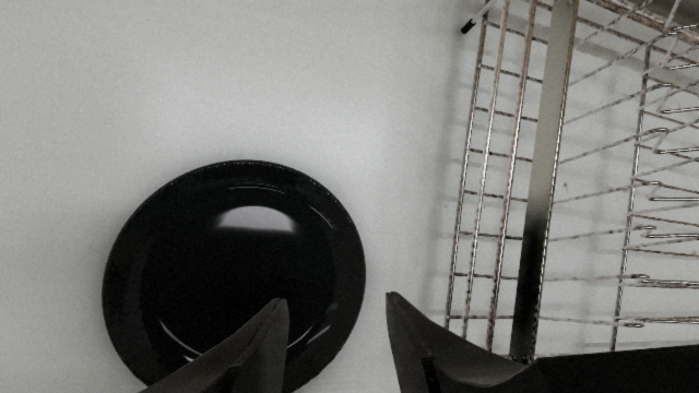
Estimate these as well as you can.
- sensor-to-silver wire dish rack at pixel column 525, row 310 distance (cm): 16.4
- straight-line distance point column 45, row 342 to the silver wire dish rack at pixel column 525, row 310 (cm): 25.7
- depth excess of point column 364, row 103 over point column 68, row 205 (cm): 5.4
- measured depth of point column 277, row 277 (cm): 23.1
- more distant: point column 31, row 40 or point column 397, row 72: point column 397, row 72
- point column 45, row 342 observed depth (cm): 19.4
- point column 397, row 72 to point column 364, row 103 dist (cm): 3.6
